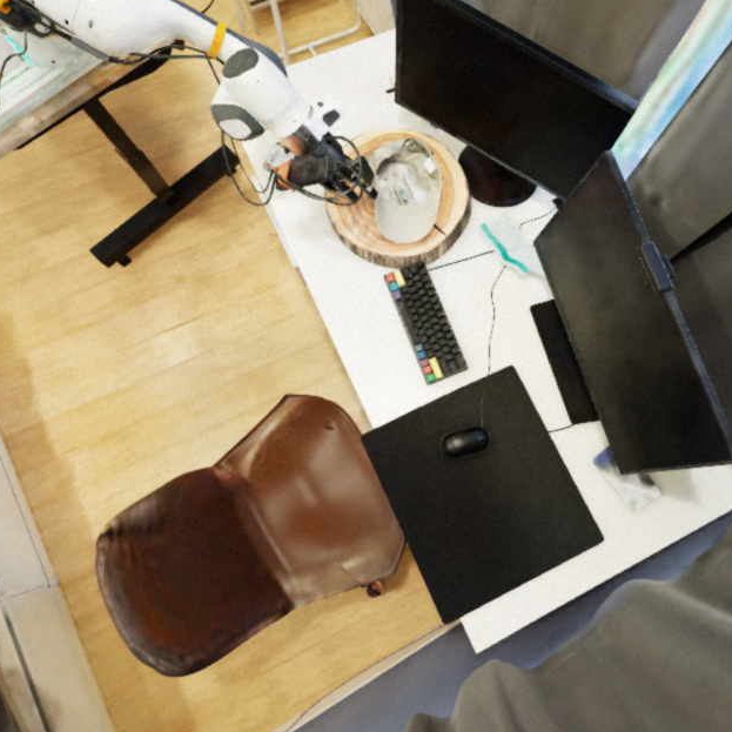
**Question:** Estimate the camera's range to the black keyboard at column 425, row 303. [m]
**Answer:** 1.24 meters

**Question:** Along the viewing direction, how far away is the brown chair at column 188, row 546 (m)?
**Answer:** 1.27 meters

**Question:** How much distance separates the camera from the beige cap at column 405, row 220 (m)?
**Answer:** 1.22 meters

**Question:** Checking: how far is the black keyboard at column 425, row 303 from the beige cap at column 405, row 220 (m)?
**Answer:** 0.20 meters

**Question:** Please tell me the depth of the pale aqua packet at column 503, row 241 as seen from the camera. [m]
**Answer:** 1.27 meters

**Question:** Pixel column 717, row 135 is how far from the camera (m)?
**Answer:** 0.68 meters

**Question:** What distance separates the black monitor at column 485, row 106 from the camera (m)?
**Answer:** 1.09 meters

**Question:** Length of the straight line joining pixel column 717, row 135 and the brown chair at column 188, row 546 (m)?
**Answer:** 1.30 meters

